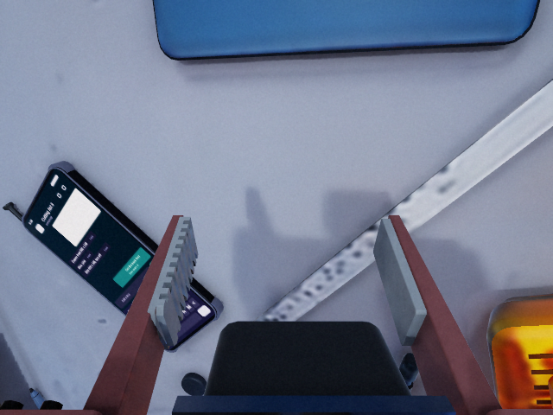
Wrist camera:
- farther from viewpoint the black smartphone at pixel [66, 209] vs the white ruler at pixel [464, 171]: The black smartphone
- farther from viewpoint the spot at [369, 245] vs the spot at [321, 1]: The spot at [369, 245]
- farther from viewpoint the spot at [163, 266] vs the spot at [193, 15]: The spot at [193, 15]
